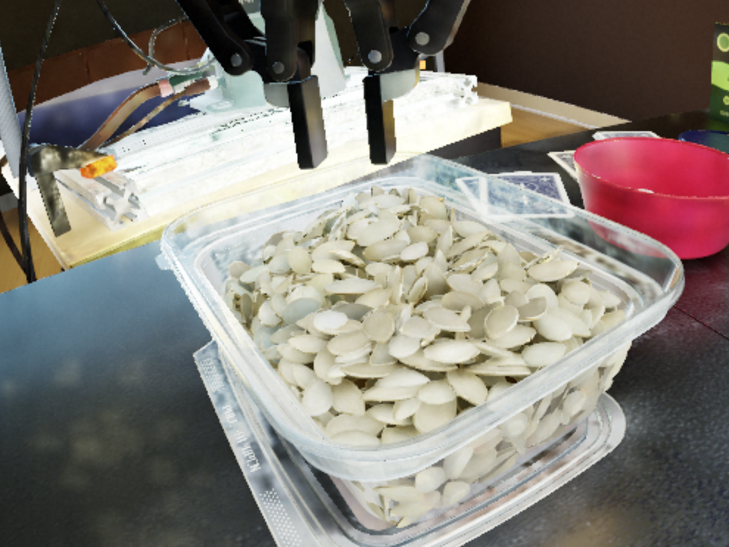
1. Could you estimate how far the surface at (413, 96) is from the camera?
The depth of the surface at (413, 96) is 66.6 centimeters.
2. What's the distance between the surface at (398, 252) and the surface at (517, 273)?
The surface at (398, 252) and the surface at (517, 273) are 6.0 centimeters apart.
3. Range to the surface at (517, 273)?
From the lens, the surface at (517, 273) is about 19.5 centimeters away.
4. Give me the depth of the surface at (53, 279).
The distance from the camera to the surface at (53, 279) is 38.0 centimeters.
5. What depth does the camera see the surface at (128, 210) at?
The depth of the surface at (128, 210) is 48.2 centimeters.
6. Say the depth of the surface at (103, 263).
From the lens, the surface at (103, 263) is about 39.2 centimeters away.
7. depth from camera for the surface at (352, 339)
The distance from the camera to the surface at (352, 339) is 16.8 centimeters.
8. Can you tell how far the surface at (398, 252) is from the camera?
The depth at the surface at (398, 252) is 24.0 centimeters.
